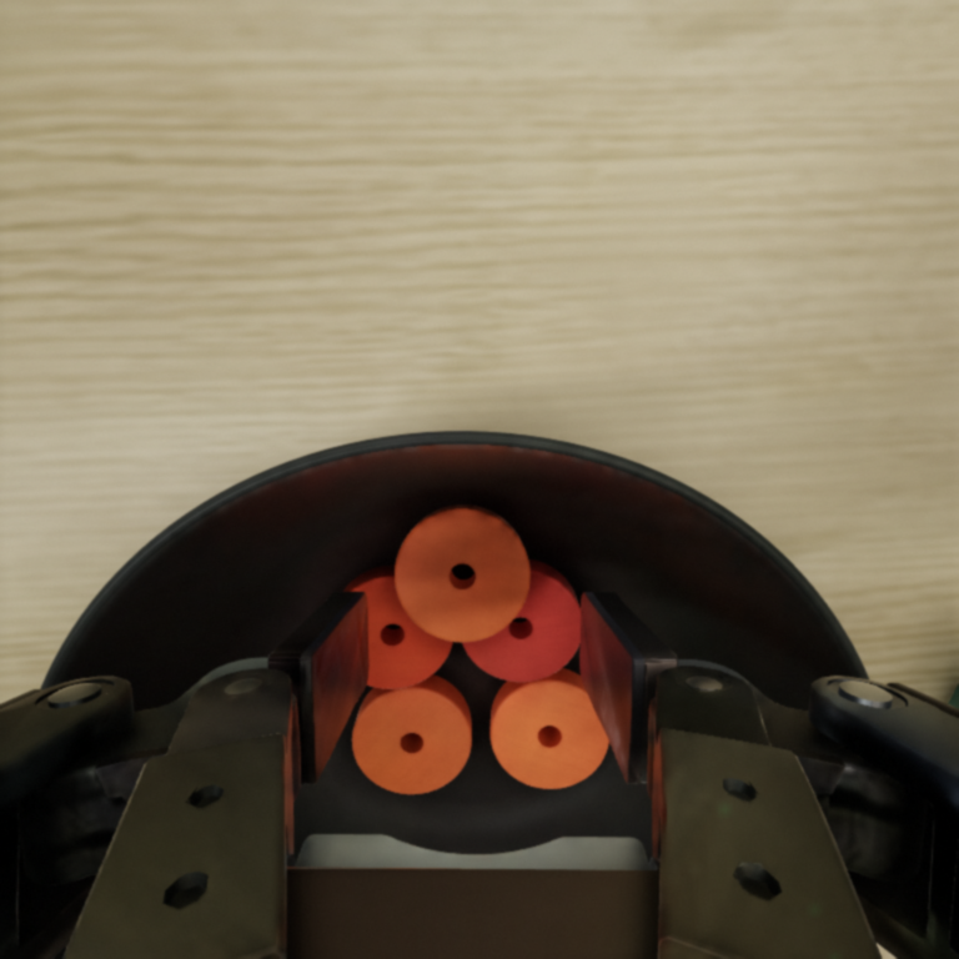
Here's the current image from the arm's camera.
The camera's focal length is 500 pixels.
> Depth estimate for the orange ring at column 452, row 616, please.
13.2 cm.
> lateral delta fingertips to the orange ring at column 452, row 616
Left 0.6 cm.
> what's the side-to-side gap from the fingers to the spot at column 398, row 225
Left 2.1 cm.
> what's the side-to-side gap from the fingers to the spot at column 362, row 16
Left 2.9 cm.
> lateral/vertical alignment correction for the spot at column 467, row 317
Left 0.2 cm; up 7.9 cm.
